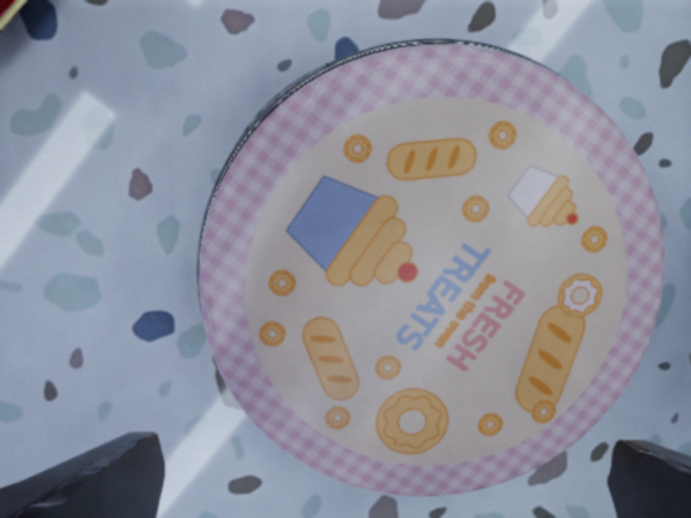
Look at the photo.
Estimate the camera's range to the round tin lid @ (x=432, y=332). Approximately 8 inches.
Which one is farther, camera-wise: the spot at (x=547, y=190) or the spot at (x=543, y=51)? The spot at (x=543, y=51).
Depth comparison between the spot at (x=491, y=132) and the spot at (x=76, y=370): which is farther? The spot at (x=76, y=370).
